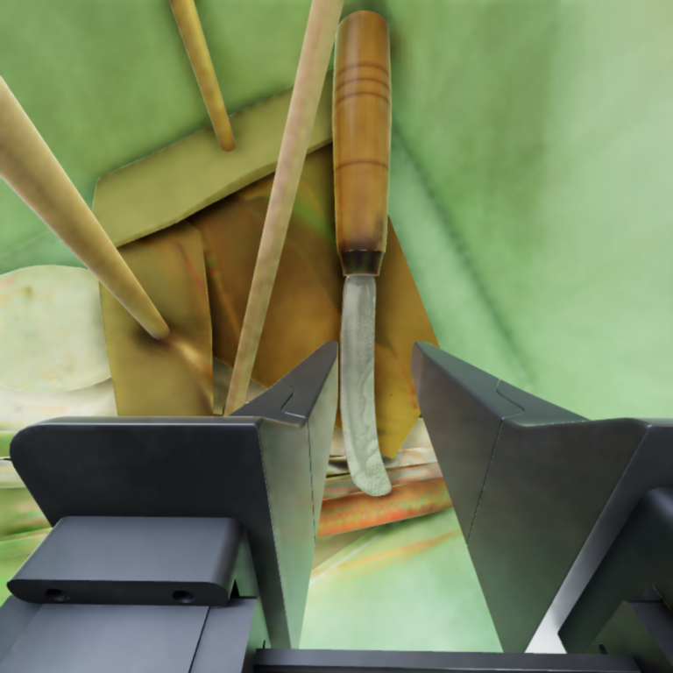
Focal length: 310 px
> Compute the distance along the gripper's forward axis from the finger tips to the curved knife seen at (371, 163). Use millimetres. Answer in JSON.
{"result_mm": 40}
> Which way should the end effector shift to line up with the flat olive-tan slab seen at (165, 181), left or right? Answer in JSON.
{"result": "left"}
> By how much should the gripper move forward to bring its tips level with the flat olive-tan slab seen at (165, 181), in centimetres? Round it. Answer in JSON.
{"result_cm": 4}
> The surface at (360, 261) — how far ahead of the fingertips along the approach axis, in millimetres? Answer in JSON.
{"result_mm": 30}
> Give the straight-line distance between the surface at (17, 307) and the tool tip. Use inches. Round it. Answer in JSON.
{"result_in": 5}
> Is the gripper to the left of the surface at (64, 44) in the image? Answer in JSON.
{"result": false}
